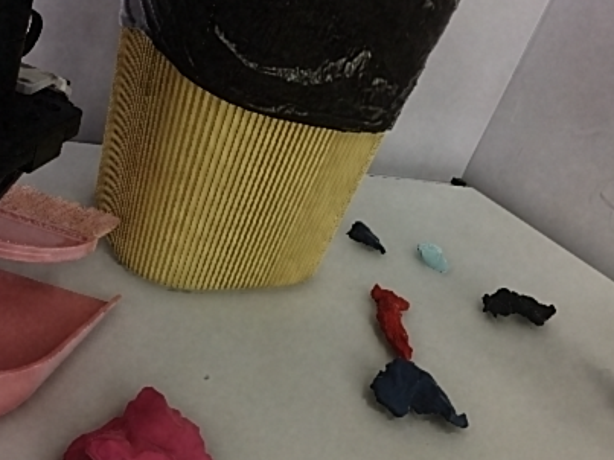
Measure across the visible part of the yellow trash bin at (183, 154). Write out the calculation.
True size ≈ 22.0 cm
Opposite edges: (103, 138), (334, 233)
Size in pixels = √((334 − 103)² + (233 − 138)²) = 250 px
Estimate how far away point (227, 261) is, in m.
0.416
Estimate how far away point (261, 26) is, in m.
0.326
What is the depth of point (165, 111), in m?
0.358
